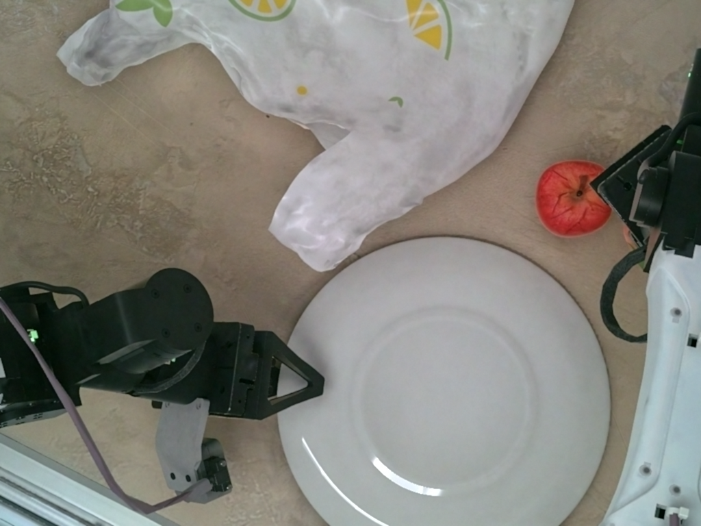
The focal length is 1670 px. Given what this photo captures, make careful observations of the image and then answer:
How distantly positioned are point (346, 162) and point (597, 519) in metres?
0.329

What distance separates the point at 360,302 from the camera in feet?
4.176

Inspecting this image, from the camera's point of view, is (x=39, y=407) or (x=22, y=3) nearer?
(x=39, y=407)

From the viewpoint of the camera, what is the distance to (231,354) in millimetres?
1171

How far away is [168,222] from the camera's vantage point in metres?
1.307

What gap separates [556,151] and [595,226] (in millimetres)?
84

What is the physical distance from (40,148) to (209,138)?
134mm

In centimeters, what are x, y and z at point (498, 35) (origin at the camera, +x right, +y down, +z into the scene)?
(11.3, -17.4, 127.6)

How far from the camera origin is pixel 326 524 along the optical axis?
49.90 inches

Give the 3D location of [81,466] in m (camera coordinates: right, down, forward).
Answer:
(-0.206, 0.156, 1.280)

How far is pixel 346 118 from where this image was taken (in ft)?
4.094

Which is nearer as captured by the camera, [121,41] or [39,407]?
[39,407]

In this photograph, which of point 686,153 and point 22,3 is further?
point 22,3

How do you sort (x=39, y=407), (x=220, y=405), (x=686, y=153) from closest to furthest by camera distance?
1. (x=686, y=153)
2. (x=39, y=407)
3. (x=220, y=405)

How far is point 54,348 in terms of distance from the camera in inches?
43.94

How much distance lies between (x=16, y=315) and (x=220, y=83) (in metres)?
0.318

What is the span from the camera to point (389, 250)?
4.221 feet

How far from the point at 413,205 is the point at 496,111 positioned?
10.6cm

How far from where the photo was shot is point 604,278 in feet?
4.227

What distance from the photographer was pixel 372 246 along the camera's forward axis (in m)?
1.298

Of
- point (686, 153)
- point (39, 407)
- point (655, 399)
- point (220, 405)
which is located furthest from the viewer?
point (220, 405)

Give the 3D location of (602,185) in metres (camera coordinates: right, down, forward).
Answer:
(0.168, -0.052, 1.117)

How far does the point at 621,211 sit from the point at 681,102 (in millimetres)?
225
